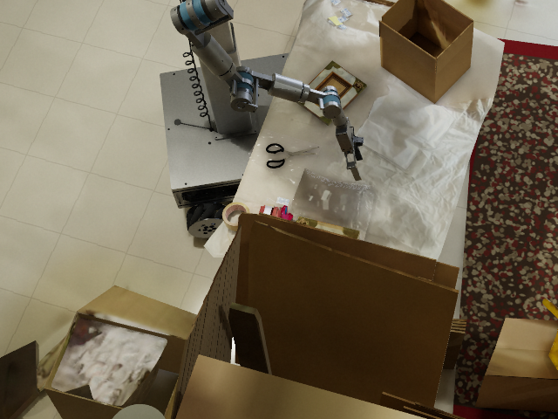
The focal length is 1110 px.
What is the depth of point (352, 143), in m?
3.744
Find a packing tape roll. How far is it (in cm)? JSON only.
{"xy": [227, 211], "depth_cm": 404.9}
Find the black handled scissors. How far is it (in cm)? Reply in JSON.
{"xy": [282, 148], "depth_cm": 416.7}
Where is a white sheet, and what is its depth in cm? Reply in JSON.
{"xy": [398, 120], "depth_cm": 418.9}
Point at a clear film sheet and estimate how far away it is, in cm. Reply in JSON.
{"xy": [290, 166], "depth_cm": 414.5}
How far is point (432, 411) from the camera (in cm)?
343.8
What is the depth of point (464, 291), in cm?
441.5
